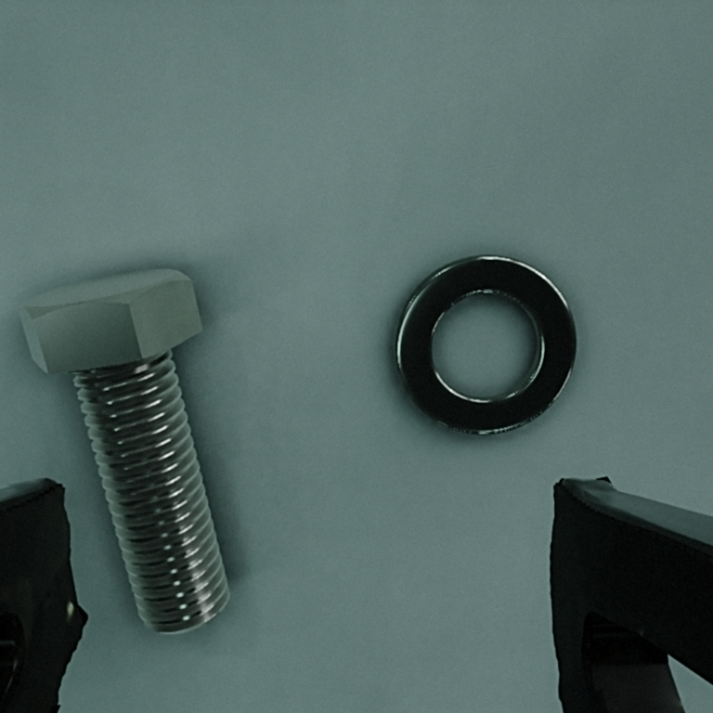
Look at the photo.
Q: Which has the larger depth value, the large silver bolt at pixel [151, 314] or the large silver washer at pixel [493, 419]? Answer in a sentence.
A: The large silver washer sits farther back.
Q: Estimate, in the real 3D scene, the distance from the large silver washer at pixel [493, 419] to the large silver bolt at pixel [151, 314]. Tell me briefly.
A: About 6.9 centimeters.
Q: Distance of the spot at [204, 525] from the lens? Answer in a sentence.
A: Its depth is about 14.8 centimeters.
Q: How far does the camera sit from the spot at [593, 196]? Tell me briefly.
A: 15.1 centimeters or so.
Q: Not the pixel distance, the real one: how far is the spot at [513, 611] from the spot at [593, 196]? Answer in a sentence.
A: That's roughly 8.7 centimeters.
